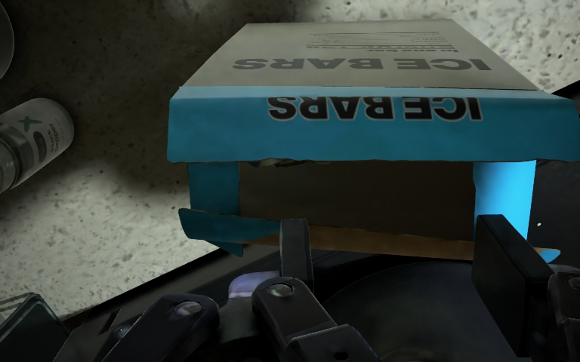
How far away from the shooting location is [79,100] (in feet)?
1.500

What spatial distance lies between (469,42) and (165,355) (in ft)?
0.884

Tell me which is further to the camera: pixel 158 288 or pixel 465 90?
pixel 158 288

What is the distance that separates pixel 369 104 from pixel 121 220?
0.345 metres

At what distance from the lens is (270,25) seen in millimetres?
412

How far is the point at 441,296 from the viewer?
14.48 inches

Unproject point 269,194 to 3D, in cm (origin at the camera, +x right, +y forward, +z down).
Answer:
(-1.1, 30.6, 0.7)

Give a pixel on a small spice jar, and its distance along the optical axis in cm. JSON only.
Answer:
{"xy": [35, 123], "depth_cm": 41.5}

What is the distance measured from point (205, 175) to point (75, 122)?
258 millimetres

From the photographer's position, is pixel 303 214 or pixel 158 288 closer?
pixel 303 214

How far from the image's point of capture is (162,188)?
480 mm

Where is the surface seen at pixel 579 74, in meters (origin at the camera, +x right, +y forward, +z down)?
(0.204, 0.425, -0.075)

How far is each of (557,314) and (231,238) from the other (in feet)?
0.465

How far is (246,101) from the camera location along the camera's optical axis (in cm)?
19.9

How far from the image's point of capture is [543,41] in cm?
41.9

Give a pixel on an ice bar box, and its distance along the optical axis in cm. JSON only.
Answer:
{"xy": [438, 163], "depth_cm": 34.4}

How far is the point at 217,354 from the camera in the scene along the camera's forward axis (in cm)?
11.7

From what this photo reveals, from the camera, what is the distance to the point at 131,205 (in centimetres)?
48.7

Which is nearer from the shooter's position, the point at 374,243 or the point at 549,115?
the point at 549,115
